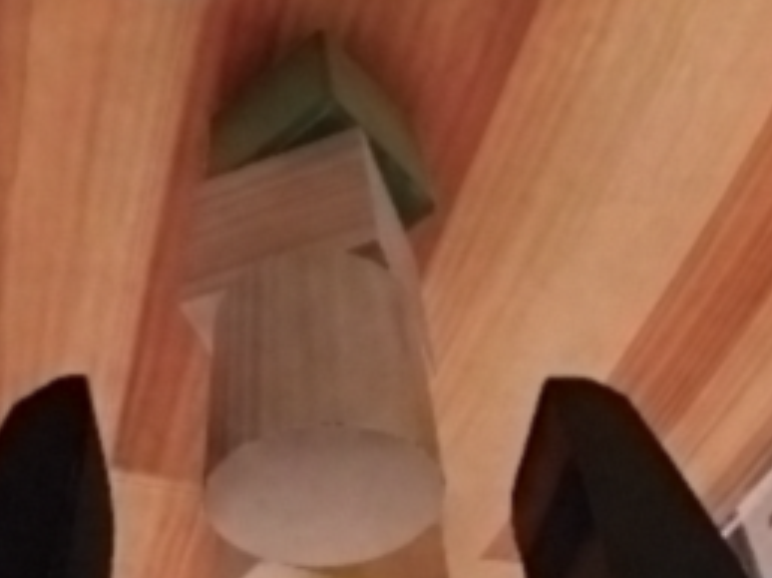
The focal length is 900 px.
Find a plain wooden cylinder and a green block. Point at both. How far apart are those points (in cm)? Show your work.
Plain wooden cylinder: at (300, 444), depth ~ 9.6 cm
Green block: at (315, 91), depth ~ 14.1 cm
Difference across the image ~ 4.8 cm
Depth difference = 14.1 - 9.6 = 4.5 cm
Distance = sqrt(difference across the image**2 + depth difference**2) = sqrt(4.8**2 + 4.5**2) = 6.6 cm
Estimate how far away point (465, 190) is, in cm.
18.1
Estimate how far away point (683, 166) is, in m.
0.176
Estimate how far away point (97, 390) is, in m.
0.220
